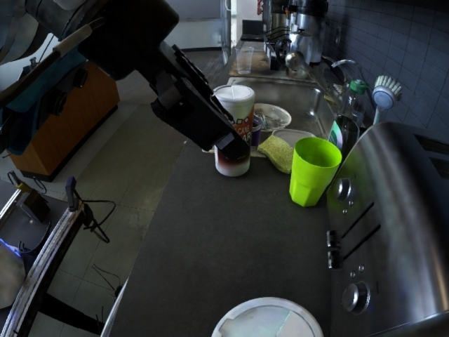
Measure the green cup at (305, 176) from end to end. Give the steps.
True size ≈ 13.2 cm
Edges: (293, 201), (324, 139)
Apparent size = sqrt((324 - 293)^2 + (201 - 139)^2) = 69 px
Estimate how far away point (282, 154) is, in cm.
51.7
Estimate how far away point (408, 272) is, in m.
0.142
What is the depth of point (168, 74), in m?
0.137
